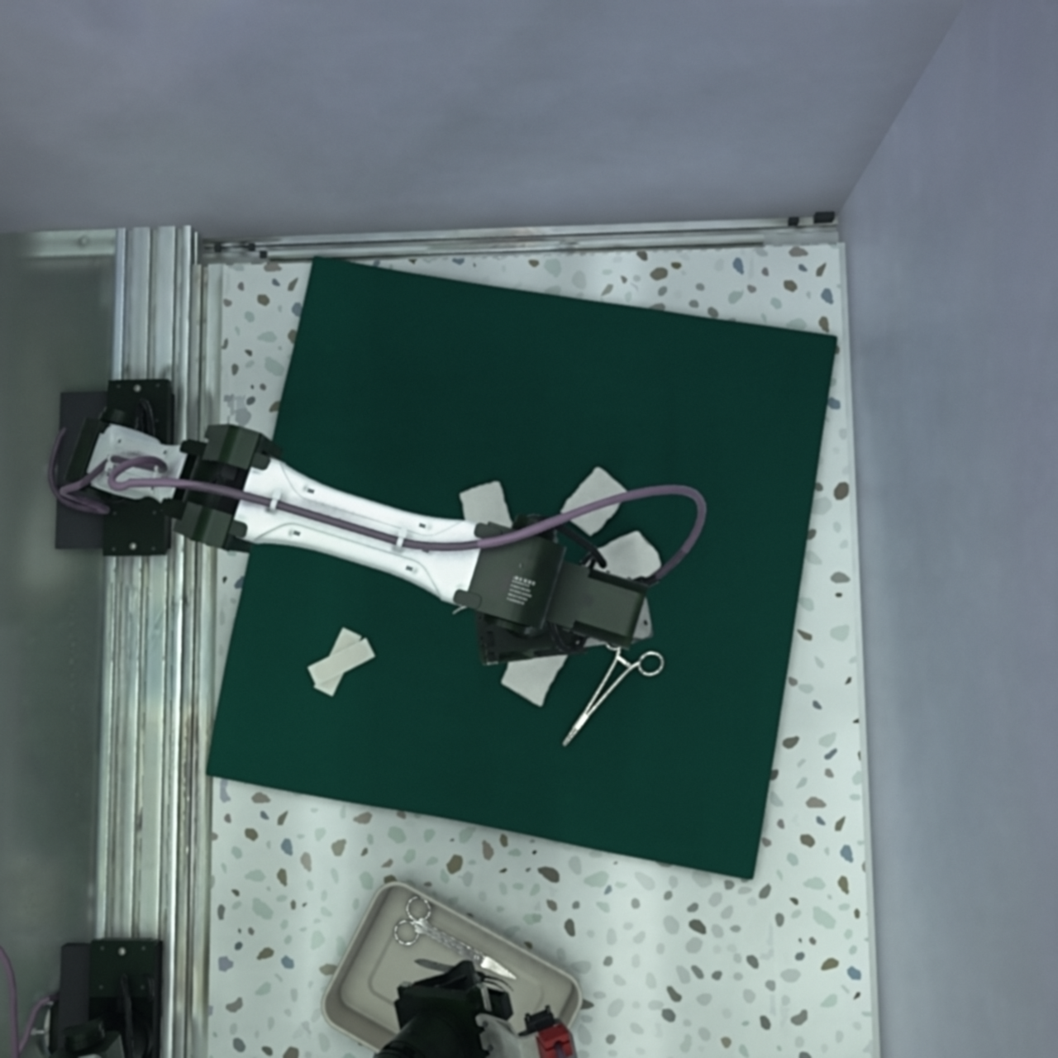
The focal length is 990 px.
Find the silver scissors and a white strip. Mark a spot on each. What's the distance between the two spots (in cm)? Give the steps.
Silver scissors: pixel (473, 955), depth ≈ 105.4 cm
White strip: pixel (359, 656), depth ≈ 109.3 cm
Offset across the image ≈ 33.7 cm
Depth offset = 109.3 − 105.4 = 3.9 cm
Total distance = √(offset across the image² + depth offset²) = √(33.7² + 3.9²) = 33.9 cm
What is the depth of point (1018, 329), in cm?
67.4
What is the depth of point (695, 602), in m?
1.078
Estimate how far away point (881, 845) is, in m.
1.019
